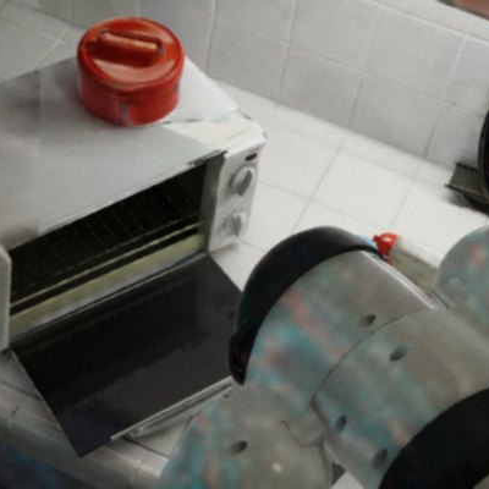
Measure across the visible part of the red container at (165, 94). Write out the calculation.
Physical span: about 11.5 cm
Edges: (78, 91), (179, 95)
Apparent span = sqrt((179 - 78)^2 + (95 - 91)^2) = 101 px
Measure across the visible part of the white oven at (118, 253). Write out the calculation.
Physical span: about 43.9 cm
Edges: (51, 64), (178, 421)
Apparent span = sqrt((178 - 51)^2 + (421 - 64)^2) = 379 px
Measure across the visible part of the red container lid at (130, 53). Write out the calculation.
Physical span: about 12.0 cm
Edges: (77, 53), (184, 53)
Apparent span = 184 - 77 = 107 px
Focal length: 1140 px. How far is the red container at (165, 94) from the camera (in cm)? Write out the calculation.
Depth = focal length * physical span / apparent span = 1140 * 11.5 / 101 = 129.8 cm
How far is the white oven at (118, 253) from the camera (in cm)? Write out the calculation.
Depth = focal length * physical span / apparent span = 1140 * 43.9 / 379 = 132.0 cm
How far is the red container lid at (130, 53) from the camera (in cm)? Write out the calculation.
Depth = focal length * physical span / apparent span = 1140 * 12.0 / 107 = 127.9 cm
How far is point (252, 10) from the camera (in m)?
1.536
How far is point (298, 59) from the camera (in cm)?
156.0
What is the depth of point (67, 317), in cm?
132.6
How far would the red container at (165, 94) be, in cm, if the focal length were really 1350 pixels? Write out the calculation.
Depth = focal length * physical span / apparent span = 1350 * 11.5 / 101 = 153.7 cm
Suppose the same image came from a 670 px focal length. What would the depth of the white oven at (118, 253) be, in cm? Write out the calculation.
Depth = focal length * physical span / apparent span = 670 * 43.9 / 379 = 77.6 cm
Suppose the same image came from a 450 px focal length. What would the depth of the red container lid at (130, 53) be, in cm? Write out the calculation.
Depth = focal length * physical span / apparent span = 450 * 12.0 / 107 = 50.5 cm
